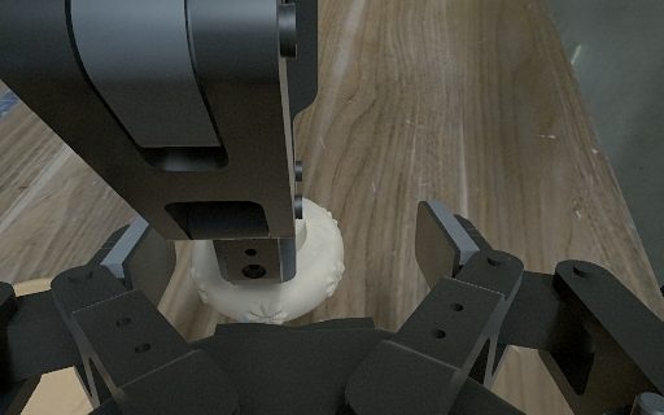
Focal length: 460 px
Operator: Can you tell how far the point at (638, 88) is from the camera (centimetres)?
Robot: 87.9 cm.
Operator: From where this photo was taken, how far away is the point at (43, 167) (centimetres)?
Robot: 31.9 cm.
Operator: How long would a straight line from the point at (448, 129) to the point at (429, 86) be (centimetres)?
Robot: 6.3 cm.
Operator: What depth would a depth sensor at the camera report for the point at (429, 86) (centimetres)?
Robot: 40.9 cm.
Operator: Camera distance of the point at (559, 170) (centimetres)?
Robot: 33.4 cm.
Operator: If I'm looking through this camera, how far away is the point at (357, 283) (centimetres)?
Robot: 26.0 cm.
Operator: In this picture, how far from the camera is the point at (448, 129) (centimetres)?
Robot: 36.5 cm.
Operator: What is the true 3D distance from the point at (559, 170) to the point at (638, 88) (centimetres)?
Robot: 71.8 cm.
